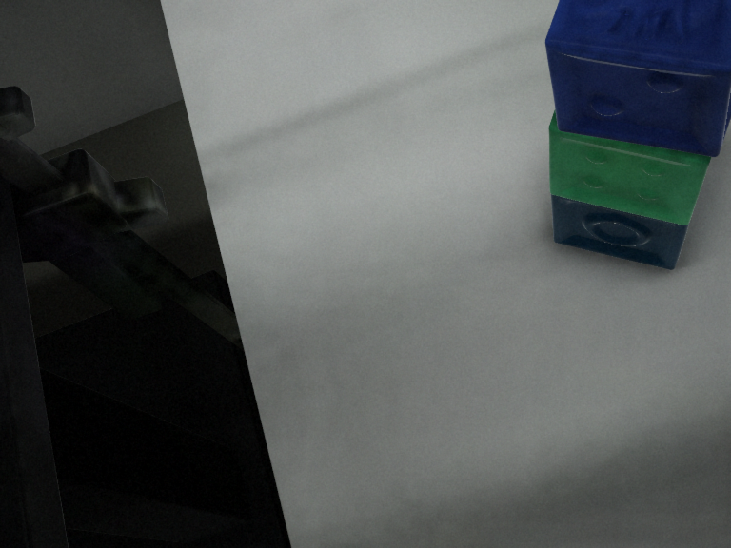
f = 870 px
farther from lens, point [271, 165] or the dark blue cube at [608, 228] = point [271, 165]
the green cube at [631, 189] / the dark blue cube at [608, 228] distance (mm) = 46
viewer distance to point [644, 167] (mm) = 306
measured depth of the green cube at [631, 189] (mm) = 326
